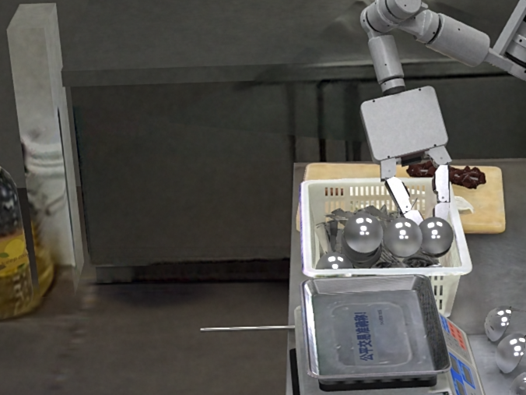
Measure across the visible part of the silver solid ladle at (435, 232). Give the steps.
True size ≈ 7.2 cm
Opposite edges: (435, 216), (437, 253)
Size in the image = √((437 - 435)² + (253 - 216)²) = 37 px
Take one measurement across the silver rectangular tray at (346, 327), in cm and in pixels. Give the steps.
True size ≈ 23.8 cm
Opposite edges: (302, 330), (441, 324)
Size in the image = √((441 - 302)² + (330 - 324)²) = 139 px
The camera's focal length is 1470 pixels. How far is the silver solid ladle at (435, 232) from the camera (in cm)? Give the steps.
Depth = focal length × true size / size in the image = 1470 × 7.2 / 37 = 286.1 cm
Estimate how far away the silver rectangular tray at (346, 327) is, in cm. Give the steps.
Depth = focal length × true size / size in the image = 1470 × 23.8 / 139 = 251.7 cm
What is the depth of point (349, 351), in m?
2.496
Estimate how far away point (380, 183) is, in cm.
311.4
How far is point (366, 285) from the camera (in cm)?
267.7
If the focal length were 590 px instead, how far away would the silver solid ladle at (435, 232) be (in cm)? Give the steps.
Depth = focal length × true size / size in the image = 590 × 7.2 / 37 = 114.8 cm
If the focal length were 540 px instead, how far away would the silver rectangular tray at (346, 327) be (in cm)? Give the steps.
Depth = focal length × true size / size in the image = 540 × 23.8 / 139 = 92.5 cm
